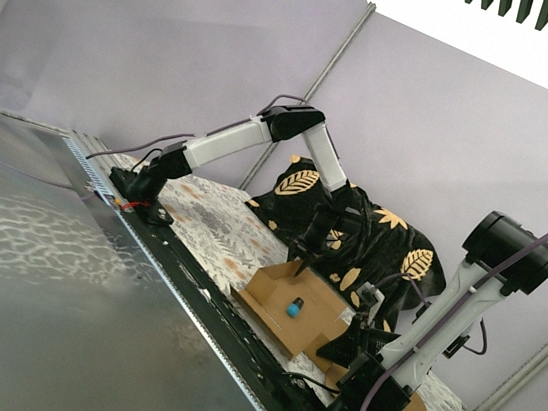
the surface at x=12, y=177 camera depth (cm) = 58.0
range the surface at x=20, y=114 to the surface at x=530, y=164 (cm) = 145.7
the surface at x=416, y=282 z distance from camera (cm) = 106.0
